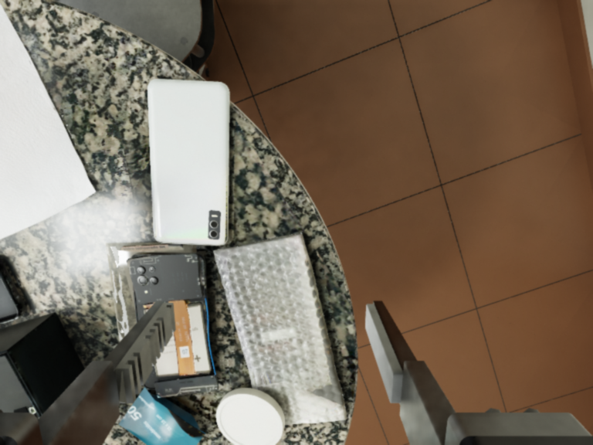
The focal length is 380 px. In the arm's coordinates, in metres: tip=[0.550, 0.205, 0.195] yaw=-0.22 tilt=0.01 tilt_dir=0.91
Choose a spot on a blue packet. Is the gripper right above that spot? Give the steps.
Blue packet: pixel (150, 426)
Going straight down, the gripper lands at: (284, 200)
Error right in the image ≈ -0.148 m
Error up in the image ≈ -0.245 m
Image right, in the arm's axes = (cos(yaw), sin(yaw)) = (cos(-0.22), sin(-0.22)) = (0.976, -0.218)
Image up, in the arm's axes = (-sin(yaw), cos(yaw)) = (0.218, 0.976)
Move = error right · image right + error up · image up = -0.148 · (0.976, -0.218) + (-0.245) · (0.218, 0.976) = (-0.198, -0.207) m
Goal = tip + move = (0.550, 0.205) + (-0.198, -0.207) = (0.352, -0.002) m
Distance to move = √((-0.198)² + (-0.207)²) = 0.286 m
Lined up (within 0.02 m)? 0.286 ≥ 0.02, so no
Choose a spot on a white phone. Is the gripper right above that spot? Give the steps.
White phone: pixel (199, 201)
Going straight down, the gripper lands at: (284, 200)
Error right in the image ≈ -0.082 m
Error up in the image ≈ 0.001 m
Image right, in the arm's axes = (cos(yaw), sin(yaw)) = (cos(-0.22), sin(-0.22)) = (0.976, -0.218)
Image up, in the arm's axes = (-sin(yaw), cos(yaw)) = (0.218, 0.976)
Move = error right · image right + error up · image up = -0.082 · (0.976, -0.218) + 0.001 · (0.218, 0.976) = (-0.080, 0.019) m
Goal = tip + move = (0.550, 0.205) + (-0.080, 0.019) = (0.470, 0.224) m
Distance to move = √((-0.080)² + 0.019²) = 0.082 m
Lined up (within 0.02 m)? 0.082 ≥ 0.02, so no
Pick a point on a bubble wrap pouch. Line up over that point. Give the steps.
Bubble wrap pouch: pixel (252, 281)
Going straight down, the gripper lands at: (284, 200)
Error right in the image ≈ -0.034 m
Error up in the image ≈ -0.082 m
Image right, in the arm's axes = (cos(yaw), sin(yaw)) = (cos(-0.22), sin(-0.22)) = (0.976, -0.218)
Image up, in the arm's axes = (-sin(yaw), cos(yaw)) = (0.218, 0.976)
Move = error right · image right + error up · image up = -0.034 · (0.976, -0.218) + (-0.082) · (0.218, 0.976) = (-0.051, -0.073) m
Goal = tip + move = (0.550, 0.205) + (-0.051, -0.073) = (0.499, 0.132) m
Distance to move = √((-0.051)² + (-0.073)²) = 0.089 m
Already lined up (within 0.02 m)? 0.089 ≥ 0.02, so no
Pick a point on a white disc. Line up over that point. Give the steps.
White disc: pixel (266, 417)
Going straight down, the gripper lands at: (284, 200)
Error right in the image ≈ -0.022 m
Error up in the image ≈ -0.236 m
Image right, in the arm's axes = (cos(yaw), sin(yaw)) = (cos(-0.22), sin(-0.22)) = (0.976, -0.218)
Image up, in the arm's axes = (-sin(yaw), cos(yaw)) = (0.218, 0.976)
Move = error right · image right + error up · image up = -0.022 · (0.976, -0.218) + (-0.236) · (0.218, 0.976) = (-0.073, -0.226) m
Goal = tip + move = (0.550, 0.205) + (-0.073, -0.226) = (0.477, -0.021) m
Distance to move = √((-0.073)² + (-0.226)²) = 0.237 m
Already lined up (within 0.02 m)? 0.237 ≥ 0.02, so no
